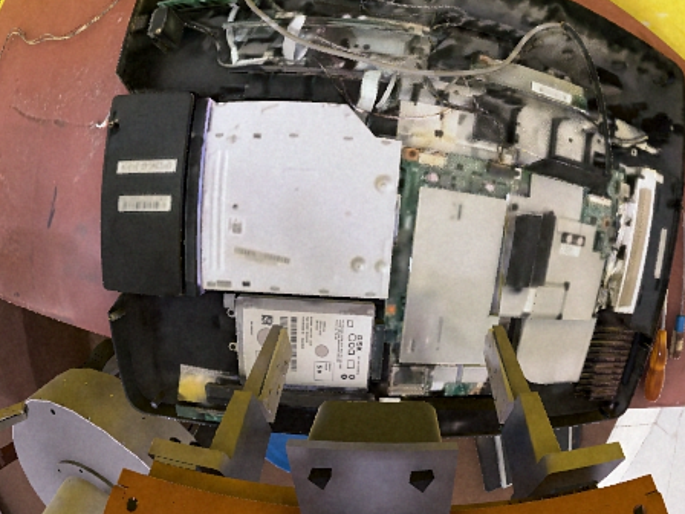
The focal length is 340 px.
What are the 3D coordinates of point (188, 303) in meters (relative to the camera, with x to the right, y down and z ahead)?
(-0.120, 0.033, 0.245)

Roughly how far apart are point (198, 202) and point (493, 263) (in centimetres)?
20.7

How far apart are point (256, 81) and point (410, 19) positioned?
4.73 inches

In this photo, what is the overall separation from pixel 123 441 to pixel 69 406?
0.405 ft

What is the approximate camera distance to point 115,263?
213 millimetres

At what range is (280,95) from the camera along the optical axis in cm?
21.4

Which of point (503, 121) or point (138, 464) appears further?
point (138, 464)

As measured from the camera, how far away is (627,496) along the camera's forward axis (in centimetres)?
4.8

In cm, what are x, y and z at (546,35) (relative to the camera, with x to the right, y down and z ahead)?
(15.6, -19.0, 20.5)

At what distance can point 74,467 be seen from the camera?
1.408ft

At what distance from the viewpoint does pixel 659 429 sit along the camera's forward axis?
76.5 centimetres

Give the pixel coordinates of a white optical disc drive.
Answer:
[245,201]

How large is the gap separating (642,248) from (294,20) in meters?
0.32

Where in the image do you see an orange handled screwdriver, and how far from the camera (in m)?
[650,390], 0.246 m

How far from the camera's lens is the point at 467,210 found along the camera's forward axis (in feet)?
0.71

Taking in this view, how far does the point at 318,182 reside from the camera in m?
0.22

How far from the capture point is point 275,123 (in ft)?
0.69

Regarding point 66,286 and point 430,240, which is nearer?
point 430,240

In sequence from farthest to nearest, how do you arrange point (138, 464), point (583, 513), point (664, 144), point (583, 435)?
point (583, 435) > point (138, 464) > point (664, 144) > point (583, 513)
